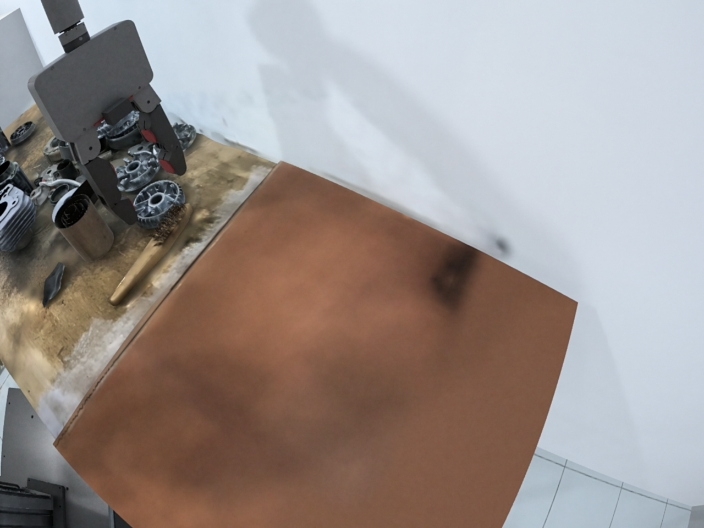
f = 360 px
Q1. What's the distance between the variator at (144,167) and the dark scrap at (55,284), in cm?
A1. 29 cm.

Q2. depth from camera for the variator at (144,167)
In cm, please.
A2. 63 cm.

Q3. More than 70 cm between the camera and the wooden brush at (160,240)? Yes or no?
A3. No.

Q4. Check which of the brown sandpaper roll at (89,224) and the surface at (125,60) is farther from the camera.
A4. The brown sandpaper roll at (89,224).

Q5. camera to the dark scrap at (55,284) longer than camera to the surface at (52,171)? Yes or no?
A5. No.

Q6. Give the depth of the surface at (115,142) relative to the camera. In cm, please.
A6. 68 cm.

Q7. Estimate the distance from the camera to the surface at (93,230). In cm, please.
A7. 50 cm.

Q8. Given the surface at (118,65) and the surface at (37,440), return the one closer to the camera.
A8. The surface at (118,65).

